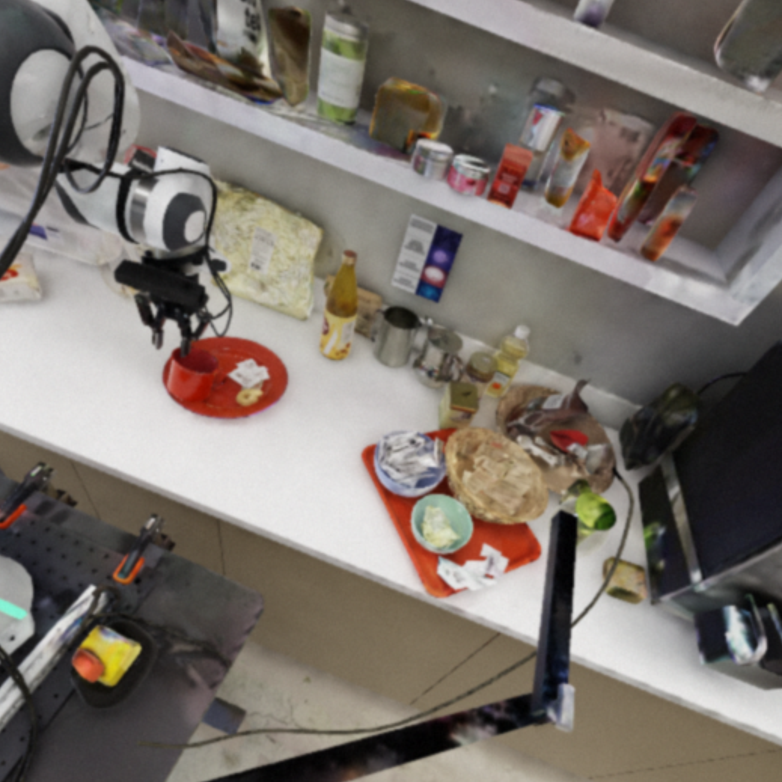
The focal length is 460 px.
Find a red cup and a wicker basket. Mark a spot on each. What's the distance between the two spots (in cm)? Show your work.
Red cup: at (196, 368), depth ~ 99.5 cm
Wicker basket: at (463, 458), depth ~ 102.0 cm
Offset across the image ~ 60.7 cm
Depth offset = 102.0 - 99.5 = 2.5 cm
Total distance = sqrt(offset across the image**2 + depth offset**2) = sqrt(60.7**2 + 2.5**2) = 60.8 cm
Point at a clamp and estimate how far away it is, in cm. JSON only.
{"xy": [154, 529], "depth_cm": 73.0}
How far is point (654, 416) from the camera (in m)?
1.10
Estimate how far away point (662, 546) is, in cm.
96.4
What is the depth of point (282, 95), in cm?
82.9
